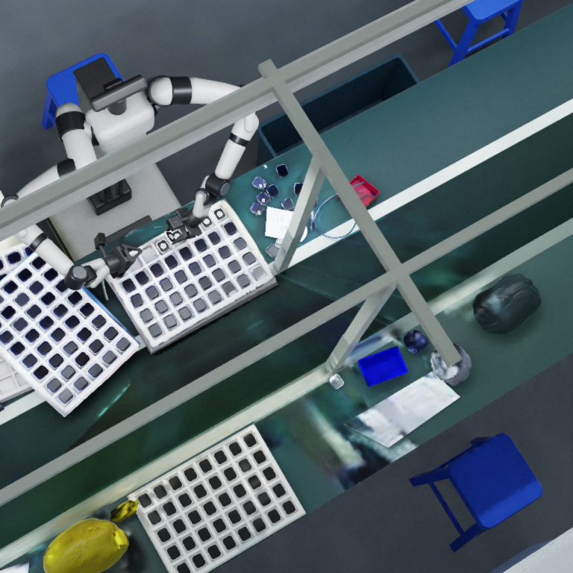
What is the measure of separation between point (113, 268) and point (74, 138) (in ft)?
1.426

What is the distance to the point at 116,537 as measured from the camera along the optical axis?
3716mm

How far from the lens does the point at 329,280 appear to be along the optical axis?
4.143 m

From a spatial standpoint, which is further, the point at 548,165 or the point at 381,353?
the point at 548,165

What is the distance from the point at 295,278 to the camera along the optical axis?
4.131 metres

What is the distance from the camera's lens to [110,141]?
3682 millimetres

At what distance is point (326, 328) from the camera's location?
4.093 metres

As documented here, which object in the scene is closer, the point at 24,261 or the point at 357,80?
the point at 24,261

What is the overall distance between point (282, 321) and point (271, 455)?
46.2cm

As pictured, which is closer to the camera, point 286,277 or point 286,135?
point 286,277

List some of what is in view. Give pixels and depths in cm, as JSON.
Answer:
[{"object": "white watch tray", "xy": [145, 258], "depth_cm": 404.7}, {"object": "black bag", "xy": [503, 297], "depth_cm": 410.0}, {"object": "yellow plastic bag", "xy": [93, 542], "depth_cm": 365.9}]

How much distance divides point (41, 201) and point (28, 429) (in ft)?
3.683

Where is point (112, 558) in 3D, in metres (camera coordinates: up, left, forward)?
(-0.840, 0.538, 3.705)

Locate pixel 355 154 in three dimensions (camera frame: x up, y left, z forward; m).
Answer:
(0.473, -0.247, 4.286)

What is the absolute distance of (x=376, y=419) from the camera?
401.6cm

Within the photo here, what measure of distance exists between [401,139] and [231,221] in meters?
0.708

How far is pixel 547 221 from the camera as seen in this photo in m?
4.297

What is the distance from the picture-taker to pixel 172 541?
3810mm
